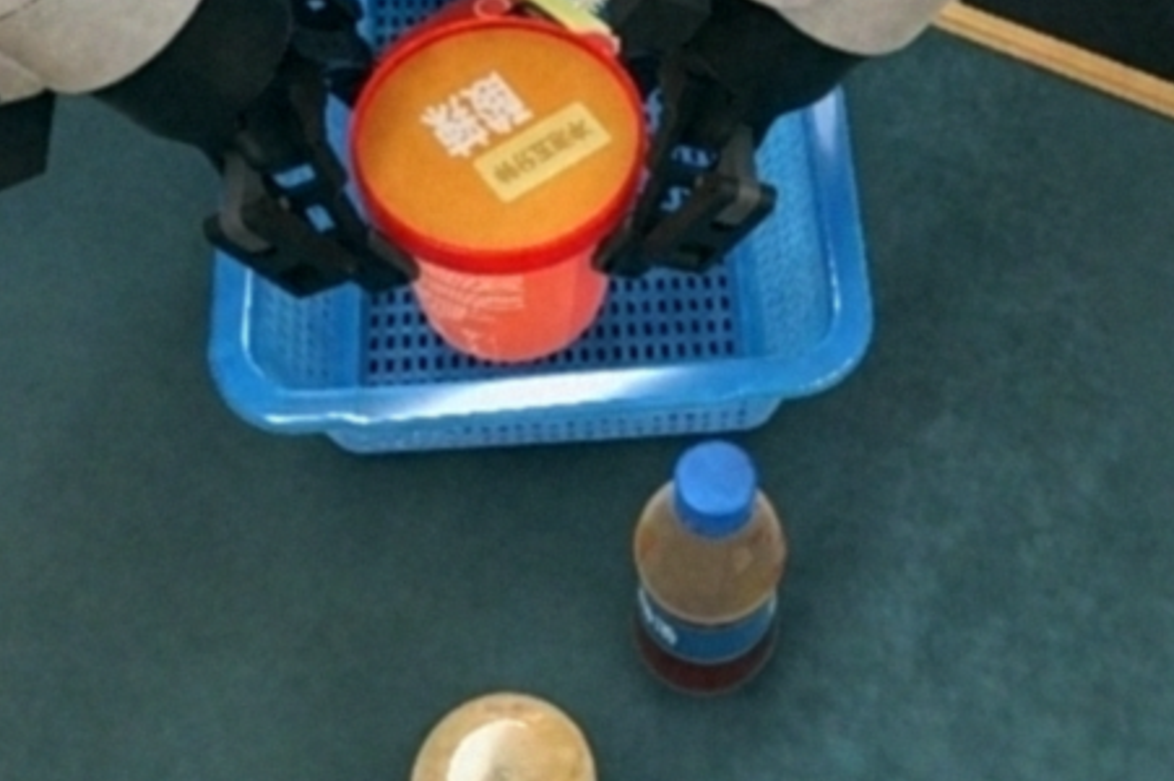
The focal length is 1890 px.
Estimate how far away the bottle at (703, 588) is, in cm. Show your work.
Actual size ≈ 5.5 cm
Edge pixels: (638, 585), (775, 593)
Apparent size = √((775 − 638)² + (593 − 585)²) = 137 px
Distance from the camera = focal length × actual size / apparent size = 1890 × 5.5 / 137 = 75.9 cm
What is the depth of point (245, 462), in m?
0.84
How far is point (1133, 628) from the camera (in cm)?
82.3
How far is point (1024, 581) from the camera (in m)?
0.83
